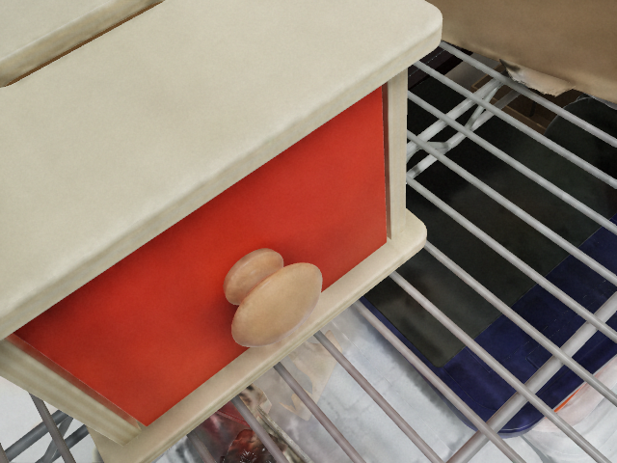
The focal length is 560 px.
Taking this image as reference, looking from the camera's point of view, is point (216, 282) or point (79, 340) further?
point (216, 282)

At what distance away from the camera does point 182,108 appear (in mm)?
138

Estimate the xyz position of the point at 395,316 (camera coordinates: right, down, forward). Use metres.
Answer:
(0.094, 0.092, 0.600)

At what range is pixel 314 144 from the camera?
15.5 centimetres

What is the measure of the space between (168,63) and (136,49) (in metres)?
0.01

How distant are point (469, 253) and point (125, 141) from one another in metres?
0.55

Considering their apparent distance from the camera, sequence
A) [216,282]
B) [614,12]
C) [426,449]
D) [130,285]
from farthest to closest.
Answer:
[614,12] > [426,449] > [216,282] > [130,285]

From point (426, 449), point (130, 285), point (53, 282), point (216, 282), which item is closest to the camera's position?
point (53, 282)

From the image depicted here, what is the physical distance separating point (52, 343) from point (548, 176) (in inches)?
25.58

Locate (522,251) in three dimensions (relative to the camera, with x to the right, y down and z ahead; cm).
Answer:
(23.9, 2.2, 62.3)

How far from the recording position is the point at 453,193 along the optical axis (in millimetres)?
679

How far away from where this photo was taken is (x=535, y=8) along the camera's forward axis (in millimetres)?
260

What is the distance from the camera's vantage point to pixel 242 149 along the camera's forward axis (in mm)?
127

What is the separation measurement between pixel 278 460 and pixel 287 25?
0.470 ft

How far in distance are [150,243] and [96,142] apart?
28 mm

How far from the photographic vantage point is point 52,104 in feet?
0.48

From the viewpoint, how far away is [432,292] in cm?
61.0

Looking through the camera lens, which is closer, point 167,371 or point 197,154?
point 197,154

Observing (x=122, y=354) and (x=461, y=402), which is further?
(x=461, y=402)

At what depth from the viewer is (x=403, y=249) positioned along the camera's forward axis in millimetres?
224

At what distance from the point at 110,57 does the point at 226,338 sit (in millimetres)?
97

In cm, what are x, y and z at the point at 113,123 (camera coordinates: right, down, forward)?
(-4.8, -2.7, 13.8)

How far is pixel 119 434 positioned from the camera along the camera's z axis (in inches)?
7.38
